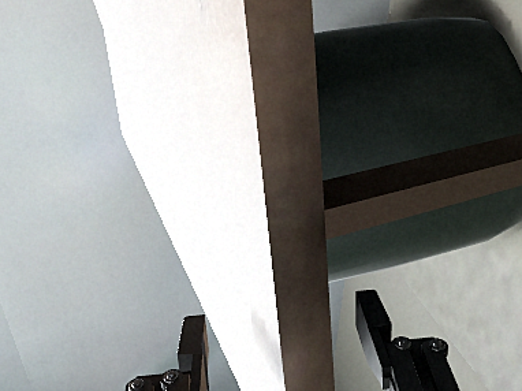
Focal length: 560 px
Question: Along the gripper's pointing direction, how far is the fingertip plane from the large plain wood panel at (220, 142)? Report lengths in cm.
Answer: 1.5

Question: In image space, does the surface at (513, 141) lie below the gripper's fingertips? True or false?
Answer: False.

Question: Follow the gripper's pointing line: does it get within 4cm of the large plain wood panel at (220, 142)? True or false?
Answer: False.

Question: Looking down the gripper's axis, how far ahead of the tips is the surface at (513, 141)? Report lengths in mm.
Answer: 325

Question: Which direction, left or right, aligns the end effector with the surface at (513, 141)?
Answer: right

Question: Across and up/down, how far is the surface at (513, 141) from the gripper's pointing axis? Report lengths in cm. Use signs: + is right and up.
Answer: (25.2, -6.0)

